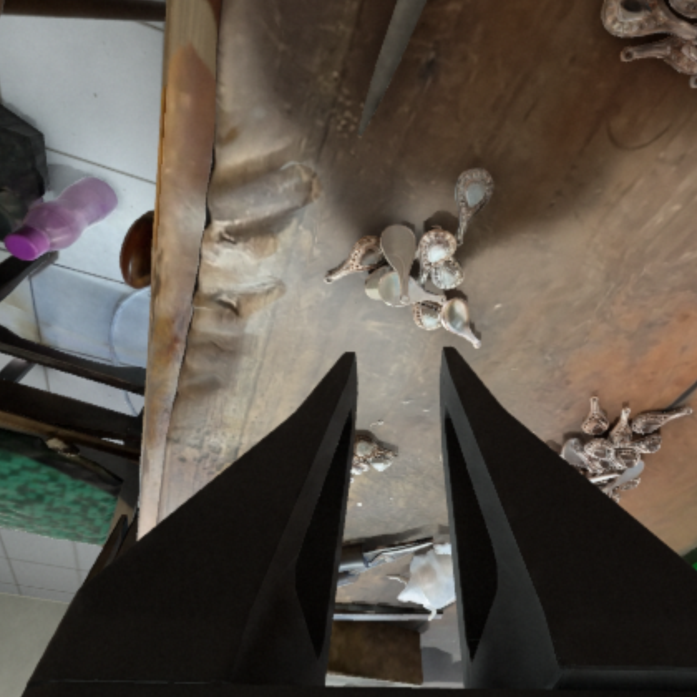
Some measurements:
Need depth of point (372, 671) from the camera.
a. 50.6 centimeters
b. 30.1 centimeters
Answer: b
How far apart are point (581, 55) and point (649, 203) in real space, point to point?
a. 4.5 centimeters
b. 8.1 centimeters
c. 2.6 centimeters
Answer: a
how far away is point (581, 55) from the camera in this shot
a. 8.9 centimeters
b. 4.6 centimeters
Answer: a
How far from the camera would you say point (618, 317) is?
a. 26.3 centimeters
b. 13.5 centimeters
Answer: b
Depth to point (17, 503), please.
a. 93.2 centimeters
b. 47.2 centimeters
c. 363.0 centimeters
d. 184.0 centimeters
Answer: a
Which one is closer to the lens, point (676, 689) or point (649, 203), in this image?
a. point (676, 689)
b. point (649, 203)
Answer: a
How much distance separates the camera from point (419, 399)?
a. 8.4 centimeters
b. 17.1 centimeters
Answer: b
